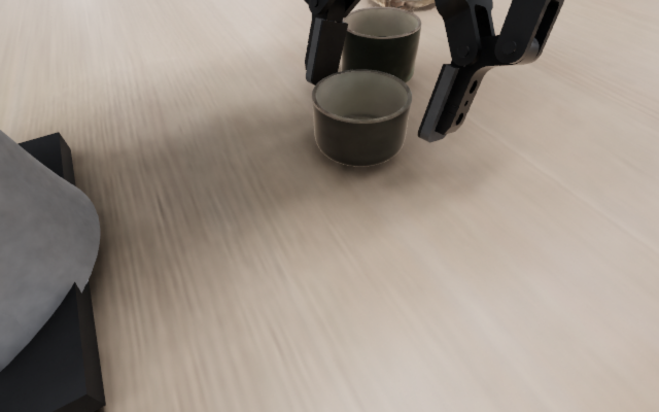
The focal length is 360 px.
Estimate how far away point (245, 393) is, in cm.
13.2
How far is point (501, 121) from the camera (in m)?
0.243
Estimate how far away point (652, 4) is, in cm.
37.6
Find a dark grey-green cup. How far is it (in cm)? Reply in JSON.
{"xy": [358, 116], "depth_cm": 24.2}
